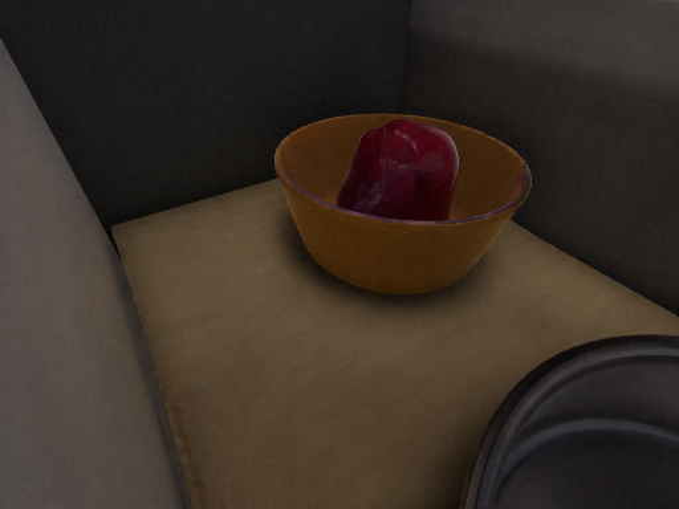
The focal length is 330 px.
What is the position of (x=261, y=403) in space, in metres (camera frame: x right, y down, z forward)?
(-0.020, 0.038, 0.085)

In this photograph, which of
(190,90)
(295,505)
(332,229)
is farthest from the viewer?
(190,90)

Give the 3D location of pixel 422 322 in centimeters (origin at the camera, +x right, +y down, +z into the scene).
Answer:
(2.6, 2.1, 10.4)

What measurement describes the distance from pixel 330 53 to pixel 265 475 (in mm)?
150

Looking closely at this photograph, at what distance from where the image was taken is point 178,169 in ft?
0.437

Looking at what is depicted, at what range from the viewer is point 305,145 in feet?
0.425

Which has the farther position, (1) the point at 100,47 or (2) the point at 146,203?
(2) the point at 146,203

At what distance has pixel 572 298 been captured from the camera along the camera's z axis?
0.112 metres

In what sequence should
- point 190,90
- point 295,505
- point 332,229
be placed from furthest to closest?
point 190,90
point 332,229
point 295,505

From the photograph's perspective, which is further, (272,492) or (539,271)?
(539,271)

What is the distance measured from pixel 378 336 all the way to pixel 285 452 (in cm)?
4.0

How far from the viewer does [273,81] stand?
0.440ft

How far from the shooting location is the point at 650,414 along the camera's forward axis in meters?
0.078

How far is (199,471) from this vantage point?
0.074m

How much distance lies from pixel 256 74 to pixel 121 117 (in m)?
0.050

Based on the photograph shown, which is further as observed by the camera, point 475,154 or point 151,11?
point 475,154

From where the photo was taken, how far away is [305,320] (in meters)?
0.103

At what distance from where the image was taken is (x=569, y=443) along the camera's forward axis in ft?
0.254

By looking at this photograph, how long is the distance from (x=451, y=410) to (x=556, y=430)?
0.024m

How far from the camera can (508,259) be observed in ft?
0.415

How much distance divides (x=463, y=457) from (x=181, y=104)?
0.458 ft

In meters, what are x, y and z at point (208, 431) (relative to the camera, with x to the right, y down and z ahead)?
(-0.031, 0.042, 0.080)

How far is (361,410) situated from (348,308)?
32 mm
